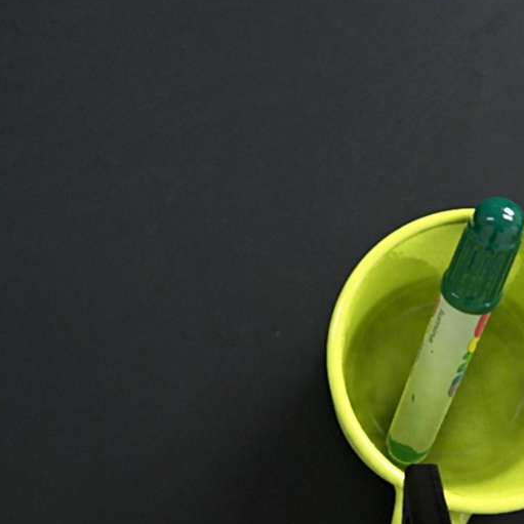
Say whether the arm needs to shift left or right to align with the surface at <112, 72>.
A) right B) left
B)

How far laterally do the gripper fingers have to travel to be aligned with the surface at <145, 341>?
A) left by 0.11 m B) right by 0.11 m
A)

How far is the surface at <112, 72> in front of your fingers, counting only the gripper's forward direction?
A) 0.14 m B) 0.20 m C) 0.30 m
B)

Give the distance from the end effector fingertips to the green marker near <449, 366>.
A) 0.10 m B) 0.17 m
A)

